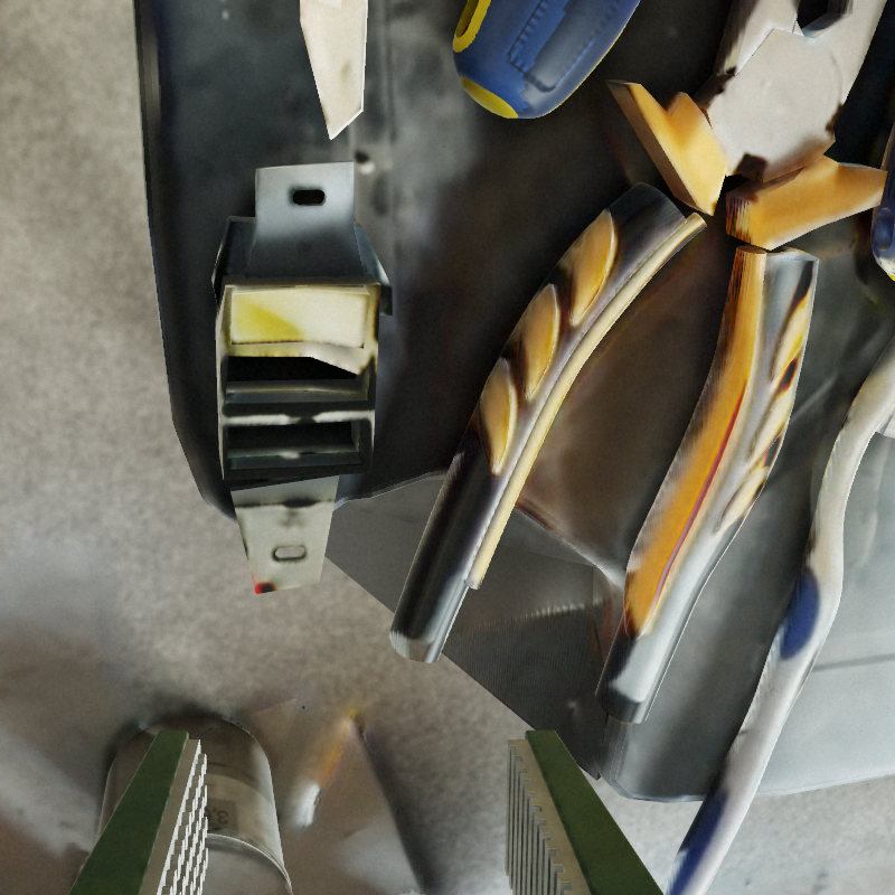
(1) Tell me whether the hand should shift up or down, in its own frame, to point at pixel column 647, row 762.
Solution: down
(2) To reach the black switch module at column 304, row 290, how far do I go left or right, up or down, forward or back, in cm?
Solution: 0.9 to the left; 7.9 up; 5.9 forward
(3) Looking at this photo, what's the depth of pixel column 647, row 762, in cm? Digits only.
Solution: 31.9
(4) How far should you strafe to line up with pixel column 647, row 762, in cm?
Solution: 7.9 to the right
